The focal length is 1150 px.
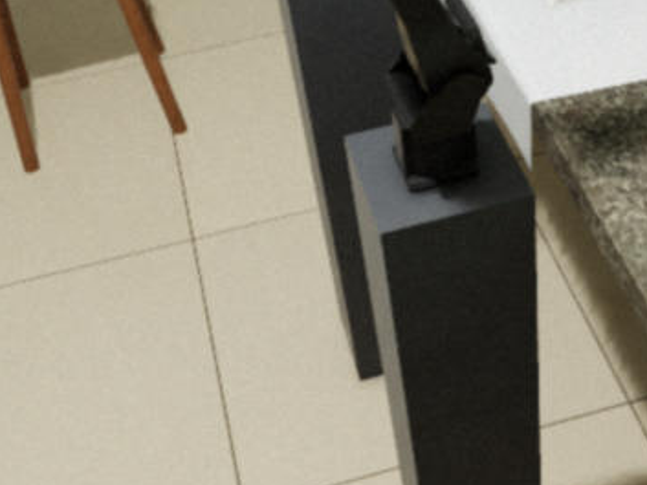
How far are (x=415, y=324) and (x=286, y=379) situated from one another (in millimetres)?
817

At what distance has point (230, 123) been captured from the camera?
235.8 cm

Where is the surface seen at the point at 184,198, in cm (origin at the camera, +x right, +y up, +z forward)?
(-26.3, 8.4, 221.1)

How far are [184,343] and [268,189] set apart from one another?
388mm

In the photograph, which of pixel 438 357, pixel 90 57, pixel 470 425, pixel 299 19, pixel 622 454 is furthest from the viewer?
pixel 90 57

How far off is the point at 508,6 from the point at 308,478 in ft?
2.708

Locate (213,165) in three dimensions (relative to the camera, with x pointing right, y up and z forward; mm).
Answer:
(-214, 151, 2269)

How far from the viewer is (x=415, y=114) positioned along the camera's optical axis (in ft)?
3.126

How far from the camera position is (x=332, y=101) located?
144.9cm

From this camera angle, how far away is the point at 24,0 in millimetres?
2811

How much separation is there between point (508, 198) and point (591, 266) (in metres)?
0.997

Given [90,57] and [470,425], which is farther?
[90,57]

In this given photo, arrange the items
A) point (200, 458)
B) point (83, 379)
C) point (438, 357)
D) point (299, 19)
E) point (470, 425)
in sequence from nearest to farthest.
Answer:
point (438, 357)
point (470, 425)
point (299, 19)
point (200, 458)
point (83, 379)

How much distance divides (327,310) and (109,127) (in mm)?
727

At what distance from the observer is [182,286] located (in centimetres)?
204.3

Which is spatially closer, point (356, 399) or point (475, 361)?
point (475, 361)

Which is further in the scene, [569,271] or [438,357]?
[569,271]

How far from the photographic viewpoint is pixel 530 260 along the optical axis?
104.2 centimetres

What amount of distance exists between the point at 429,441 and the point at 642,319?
0.357 meters

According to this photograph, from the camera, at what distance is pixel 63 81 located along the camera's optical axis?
2.545m

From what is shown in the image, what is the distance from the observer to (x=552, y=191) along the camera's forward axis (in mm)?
2081

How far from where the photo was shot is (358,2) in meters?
1.359

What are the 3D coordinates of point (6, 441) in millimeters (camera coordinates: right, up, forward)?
(-494, -312, 1852)
